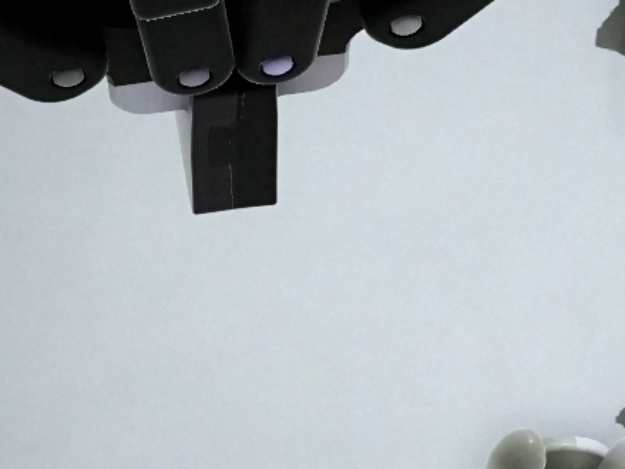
Question: I want to know how far the surface at (x=343, y=23) is from the camera.
Answer: 31.7 centimeters

Question: Tell me which of the surface at (x=201, y=415) and the surface at (x=396, y=14) sits nearer to the lens.
Answer: the surface at (x=396, y=14)

Question: Depth difference? the surface at (x=51, y=307) vs. the surface at (x=215, y=86).
Answer: 12.2 centimeters

Question: Is the surface at (x=507, y=56) less than 90 centimeters out from the lens? (yes/no)
Answer: yes

Question: how far away is the surface at (x=499, y=129) from the camera in this shot
Answer: 46.0 centimeters

Question: Calculate the distance from the surface at (x=499, y=129) to the surface at (x=507, y=56).
Answer: 1.9 centimeters

Question: Can you estimate how far the surface at (x=201, y=415) is from the surface at (x=396, y=14)?
Answer: 14.0 centimeters

